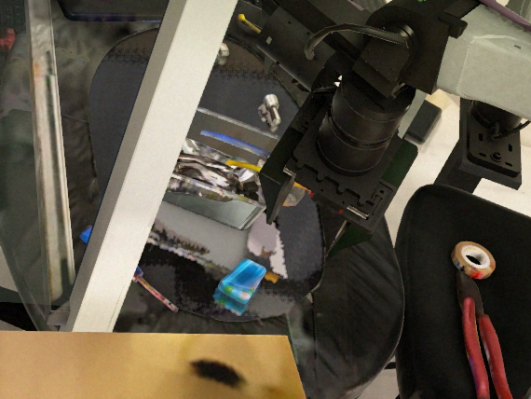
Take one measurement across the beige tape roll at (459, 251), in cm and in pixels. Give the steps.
Physical size ~ 5.0 cm
Edge pixels: (454, 247), (492, 271)
Size in the image = sqrt((492 - 454)**2 + (271 - 247)**2) = 45 px
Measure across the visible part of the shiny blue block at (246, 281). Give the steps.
Physical size ~ 2.9 cm
Edge pixels: (231, 271), (256, 288)
Size in the image = sqrt((256 - 231)**2 + (288 - 271)**2) = 30 px
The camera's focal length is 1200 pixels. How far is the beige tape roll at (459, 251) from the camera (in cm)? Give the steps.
Distance = focal length * physical size / size in the image = 1200 * 5.0 / 45 = 133.3 cm
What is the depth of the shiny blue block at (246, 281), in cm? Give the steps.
Distance = focal length * physical size / size in the image = 1200 * 2.9 / 30 = 116.0 cm
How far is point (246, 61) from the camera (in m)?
1.428
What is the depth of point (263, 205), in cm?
117.2
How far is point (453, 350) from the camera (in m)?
1.245
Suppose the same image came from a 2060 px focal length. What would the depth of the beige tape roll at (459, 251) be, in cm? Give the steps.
Distance = focal length * physical size / size in the image = 2060 * 5.0 / 45 = 228.9 cm
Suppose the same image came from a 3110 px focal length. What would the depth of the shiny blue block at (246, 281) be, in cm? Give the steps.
Distance = focal length * physical size / size in the image = 3110 * 2.9 / 30 = 300.6 cm
